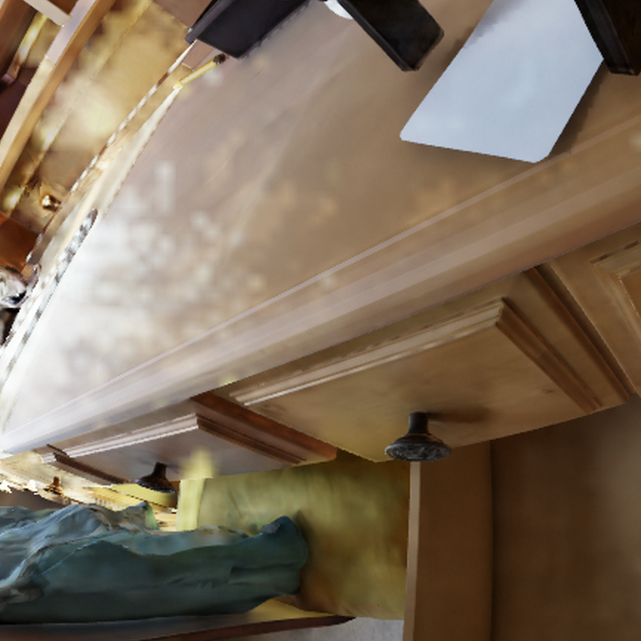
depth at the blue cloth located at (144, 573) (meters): 0.323
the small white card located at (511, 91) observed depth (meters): 0.124
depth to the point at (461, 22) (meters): 0.164
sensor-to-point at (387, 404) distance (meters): 0.234
